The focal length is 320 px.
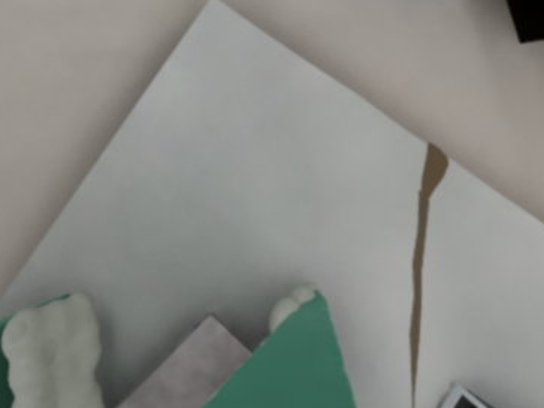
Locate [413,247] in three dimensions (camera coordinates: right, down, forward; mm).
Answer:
(30, 9, 66)

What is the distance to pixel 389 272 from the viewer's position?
66 millimetres

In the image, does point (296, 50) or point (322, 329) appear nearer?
point (322, 329)

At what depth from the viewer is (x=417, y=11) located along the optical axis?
0.079 metres

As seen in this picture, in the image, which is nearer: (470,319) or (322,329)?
(322,329)

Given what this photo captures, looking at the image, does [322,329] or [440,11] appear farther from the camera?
[440,11]

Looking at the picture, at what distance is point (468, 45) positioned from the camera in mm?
80

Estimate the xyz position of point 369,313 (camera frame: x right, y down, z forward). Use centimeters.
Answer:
(2.0, 2.2, 6.6)

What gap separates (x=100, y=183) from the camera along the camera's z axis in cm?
6.5

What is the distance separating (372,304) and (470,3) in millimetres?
80

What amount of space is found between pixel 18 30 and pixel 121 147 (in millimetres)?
48

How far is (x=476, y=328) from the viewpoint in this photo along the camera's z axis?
0.217 ft

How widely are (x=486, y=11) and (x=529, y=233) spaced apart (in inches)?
2.28

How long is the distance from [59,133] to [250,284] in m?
0.061

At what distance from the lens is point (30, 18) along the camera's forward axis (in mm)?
79

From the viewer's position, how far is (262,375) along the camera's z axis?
1.30 inches

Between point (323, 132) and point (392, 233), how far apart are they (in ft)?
0.083

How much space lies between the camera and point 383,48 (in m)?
0.080

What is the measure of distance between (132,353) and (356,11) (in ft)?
0.312

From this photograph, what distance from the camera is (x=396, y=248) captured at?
0.066 meters

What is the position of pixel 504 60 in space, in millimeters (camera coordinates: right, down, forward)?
(61, -37, 80)
